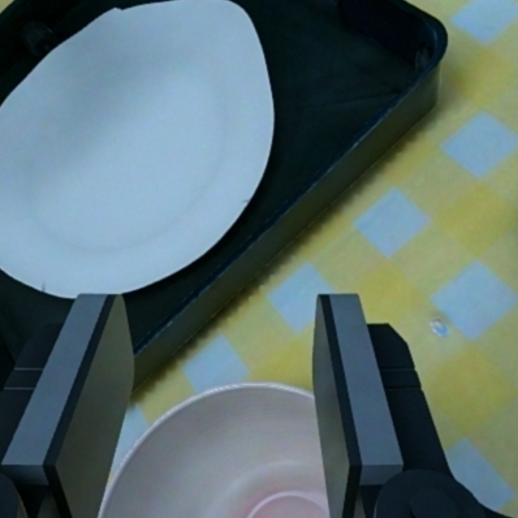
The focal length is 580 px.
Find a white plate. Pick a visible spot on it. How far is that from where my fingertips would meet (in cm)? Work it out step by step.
Where the fingertips would meet: at (219, 353), depth: about 10.2 cm
White plate: at (176, 107), depth: about 34.1 cm
Forward = object depth - fingertip depth = 34.1 - 10.2 = 23.9 cm
Right of the fingertips: about -4.2 cm
Down from the fingertips: about -11.3 cm
Distance = sqrt(forward^2 + right^2 + down^2) = sqrt(23.9^2 + (-4.2)^2 + (-11.3)^2) = 26.8 cm
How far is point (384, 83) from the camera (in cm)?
29.8
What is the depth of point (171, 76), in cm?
35.3
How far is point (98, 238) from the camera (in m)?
0.326
